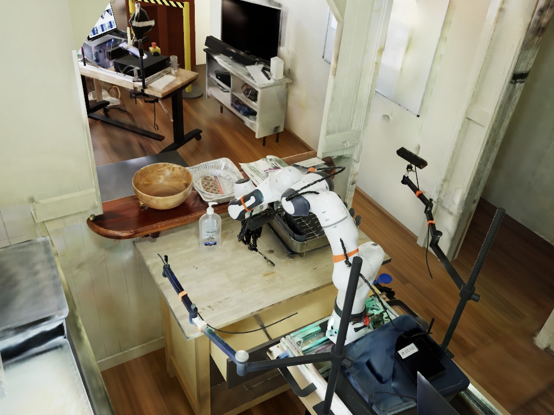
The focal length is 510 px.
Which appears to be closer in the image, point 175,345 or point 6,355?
point 6,355

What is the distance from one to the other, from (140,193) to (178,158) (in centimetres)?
144.0

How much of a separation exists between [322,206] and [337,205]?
0.053m

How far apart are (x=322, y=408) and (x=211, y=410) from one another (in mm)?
879

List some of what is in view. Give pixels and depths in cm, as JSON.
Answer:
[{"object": "large wooden bowl", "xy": [169, 194], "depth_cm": 245.8}, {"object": "dish rack", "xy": [316, 243], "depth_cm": 237.3}]

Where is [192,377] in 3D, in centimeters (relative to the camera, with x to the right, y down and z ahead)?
(-41.4, 83.7, 249.8)

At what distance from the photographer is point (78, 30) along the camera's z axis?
1.829 meters

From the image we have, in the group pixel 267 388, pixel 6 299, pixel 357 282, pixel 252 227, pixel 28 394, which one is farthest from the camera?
pixel 267 388

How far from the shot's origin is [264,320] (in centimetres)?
238.1

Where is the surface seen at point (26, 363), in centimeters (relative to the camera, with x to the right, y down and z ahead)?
(-84.2, 52.5, 170.8)

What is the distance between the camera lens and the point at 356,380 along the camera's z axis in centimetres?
167.7

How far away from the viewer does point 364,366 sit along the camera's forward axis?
173.9cm

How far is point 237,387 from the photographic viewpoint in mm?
2464

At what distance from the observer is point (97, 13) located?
183.1 centimetres

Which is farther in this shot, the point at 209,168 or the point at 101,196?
the point at 101,196

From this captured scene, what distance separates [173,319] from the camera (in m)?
2.545

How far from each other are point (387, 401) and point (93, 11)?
168.1cm

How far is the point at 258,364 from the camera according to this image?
5.088ft
